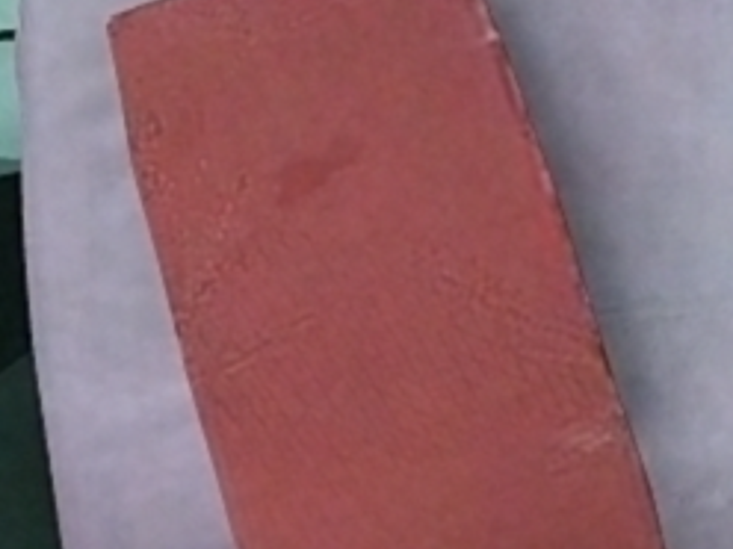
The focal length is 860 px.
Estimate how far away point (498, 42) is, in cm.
24.4
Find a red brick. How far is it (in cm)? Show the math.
Pixel: (483, 453)
Edges: (193, 401), (584, 278)
Apparent size = √((584 - 193)² + (401 - 278)²) = 410 px
Real size ≈ 11.5 cm
Distance from the camera = focal length · real size / apparent size = 860 · 11.5 / 410 = 24.1 cm
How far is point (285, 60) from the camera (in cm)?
25.1
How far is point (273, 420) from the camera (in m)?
0.232
